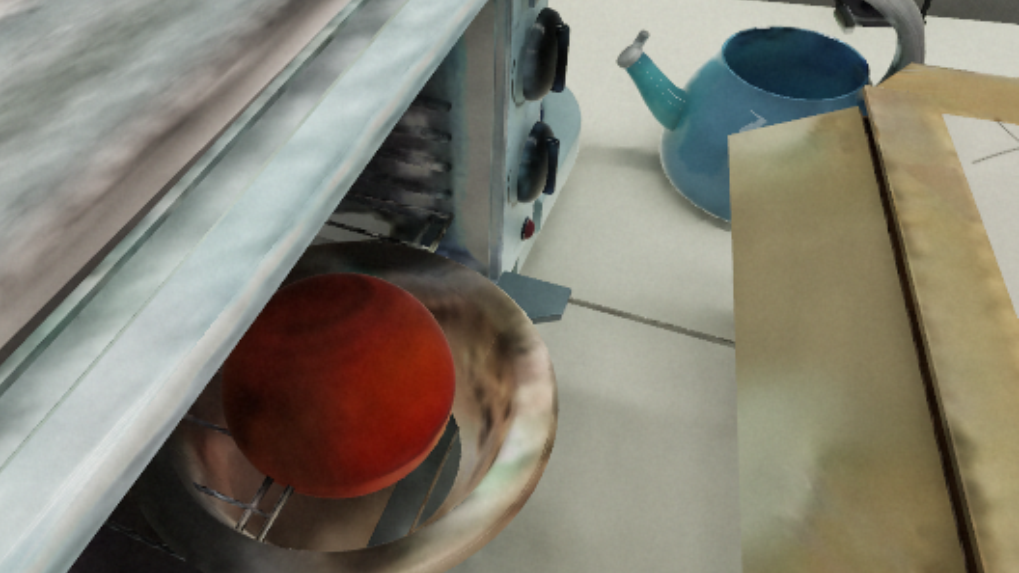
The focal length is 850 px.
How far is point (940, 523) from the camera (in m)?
0.22
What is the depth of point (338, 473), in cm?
26.6
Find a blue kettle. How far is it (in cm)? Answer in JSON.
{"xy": [821, 70], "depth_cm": 50.5}
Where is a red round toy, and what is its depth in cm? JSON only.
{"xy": [298, 384], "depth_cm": 26.4}
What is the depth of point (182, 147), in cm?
21.1
